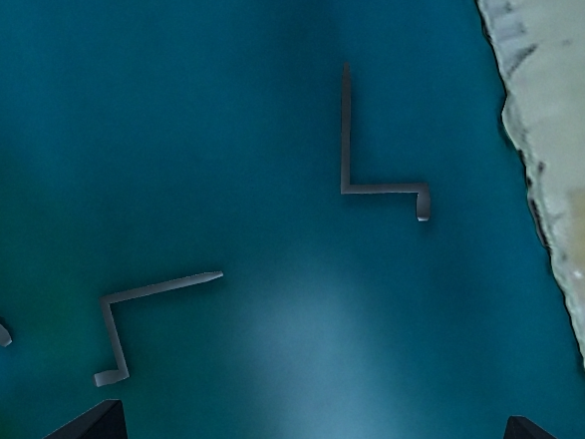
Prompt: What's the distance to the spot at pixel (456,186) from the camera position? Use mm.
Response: 183 millimetres

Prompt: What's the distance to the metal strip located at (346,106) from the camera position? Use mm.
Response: 183 millimetres

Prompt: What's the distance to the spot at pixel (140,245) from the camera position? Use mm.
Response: 186 millimetres

